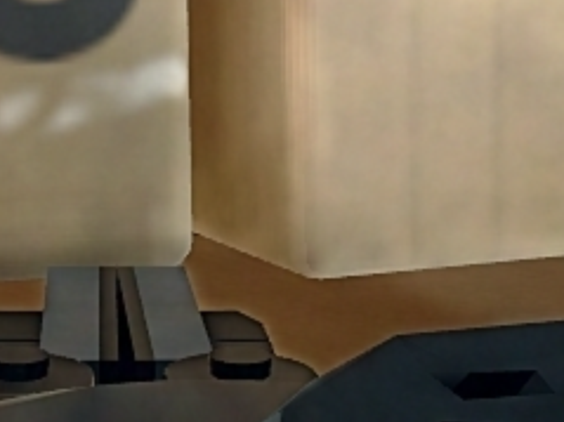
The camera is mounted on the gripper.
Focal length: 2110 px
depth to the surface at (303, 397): 2.0 centimeters
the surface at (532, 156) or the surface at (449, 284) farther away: The surface at (449, 284)
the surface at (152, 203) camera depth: 22.1 centimeters
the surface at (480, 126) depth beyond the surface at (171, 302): 4.0 centimeters
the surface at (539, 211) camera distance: 23.8 centimeters
